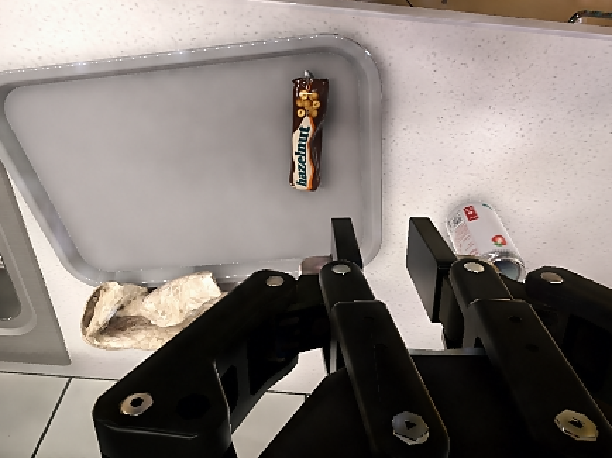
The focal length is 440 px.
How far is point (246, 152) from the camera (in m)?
0.489
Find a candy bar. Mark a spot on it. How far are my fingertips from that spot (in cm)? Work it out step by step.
Where the fingertips would meet: pixel (378, 241), depth ≈ 16.8 cm
Candy bar: pixel (302, 157), depth ≈ 45.9 cm
Ahead = object depth − fingertip depth = 45.9 − 16.8 = 29.1 cm
Right of the fingertips ≈ -2.2 cm
Down from the fingertips ≈ -6.3 cm
Distance = √(ahead² + right² + down²) = √(29.1² + (-2.2)² + (-6.3)²) = 29.9 cm
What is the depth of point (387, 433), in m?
0.067
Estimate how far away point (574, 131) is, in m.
0.467
